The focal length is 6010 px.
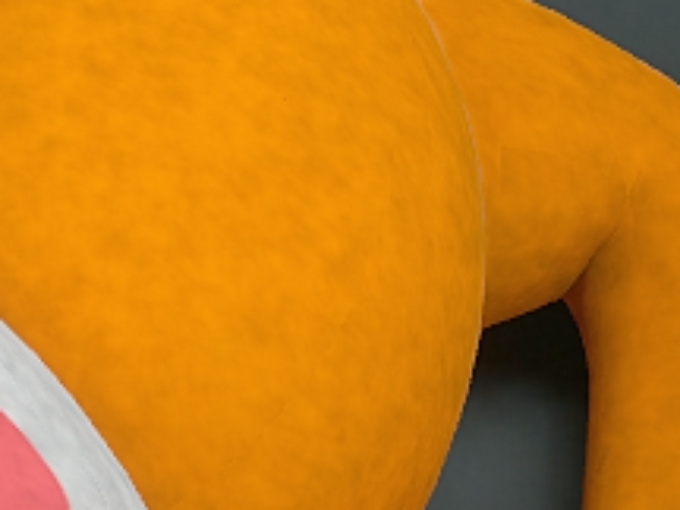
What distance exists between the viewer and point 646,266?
555 millimetres

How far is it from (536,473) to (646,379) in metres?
0.018

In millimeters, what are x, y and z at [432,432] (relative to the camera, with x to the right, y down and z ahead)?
(8, 15, 517)

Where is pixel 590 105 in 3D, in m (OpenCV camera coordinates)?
(0.023, -0.014, 0.553)

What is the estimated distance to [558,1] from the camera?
597mm

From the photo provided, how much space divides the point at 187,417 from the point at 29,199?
0.073ft

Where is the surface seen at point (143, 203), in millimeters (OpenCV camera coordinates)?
(-16, -4, 498)

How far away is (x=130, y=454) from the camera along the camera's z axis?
491 millimetres

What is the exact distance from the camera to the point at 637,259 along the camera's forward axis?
0.555 m

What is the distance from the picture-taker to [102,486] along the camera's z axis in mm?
466

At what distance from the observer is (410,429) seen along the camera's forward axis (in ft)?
1.681

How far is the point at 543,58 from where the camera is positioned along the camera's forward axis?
55.2 cm

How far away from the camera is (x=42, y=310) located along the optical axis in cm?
49.1

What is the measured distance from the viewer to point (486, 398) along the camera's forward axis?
568 mm
